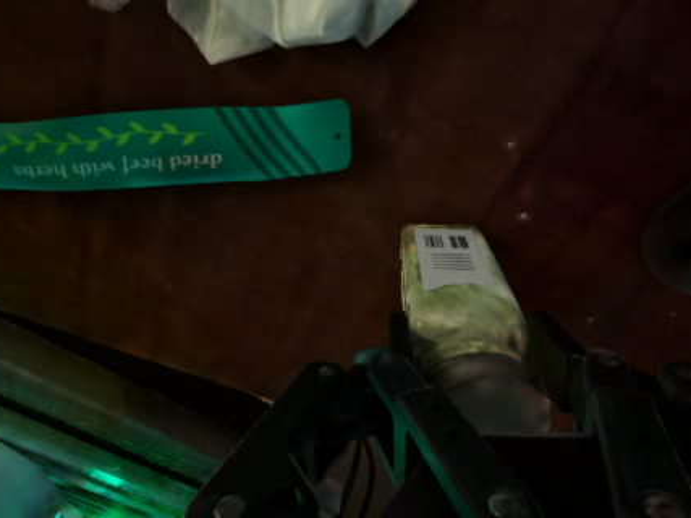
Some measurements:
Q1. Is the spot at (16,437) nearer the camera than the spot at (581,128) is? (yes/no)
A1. no

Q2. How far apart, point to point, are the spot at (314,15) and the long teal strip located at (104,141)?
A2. 0.12 m

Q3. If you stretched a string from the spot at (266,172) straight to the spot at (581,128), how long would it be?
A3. 0.15 m

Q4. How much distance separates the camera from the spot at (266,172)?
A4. 0.20 m

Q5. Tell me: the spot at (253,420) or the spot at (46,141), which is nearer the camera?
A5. the spot at (46,141)

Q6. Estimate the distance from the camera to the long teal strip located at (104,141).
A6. 0.20 m

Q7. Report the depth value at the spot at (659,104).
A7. 0.18 m

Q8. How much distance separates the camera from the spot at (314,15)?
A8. 0.16 m

